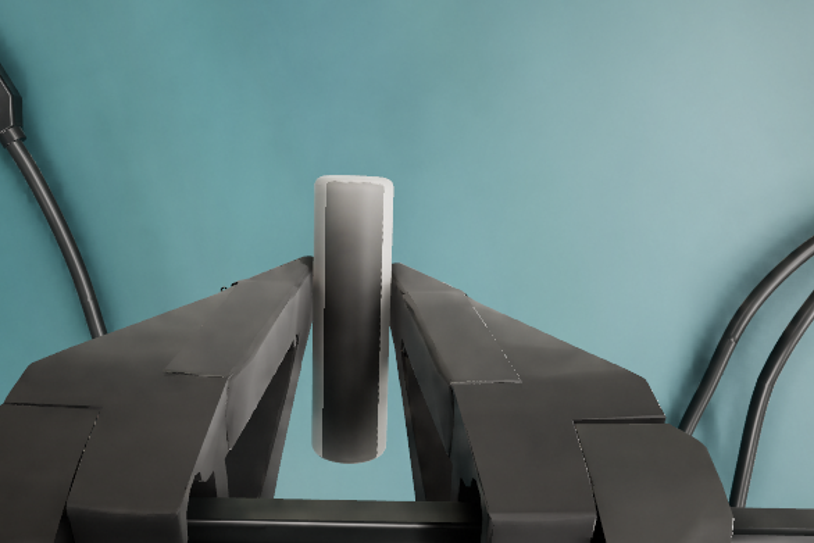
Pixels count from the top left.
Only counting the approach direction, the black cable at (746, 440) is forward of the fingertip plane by 46mm.
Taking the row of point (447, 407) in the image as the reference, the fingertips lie above it.
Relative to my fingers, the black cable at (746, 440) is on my right.
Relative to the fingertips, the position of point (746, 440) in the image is lower.
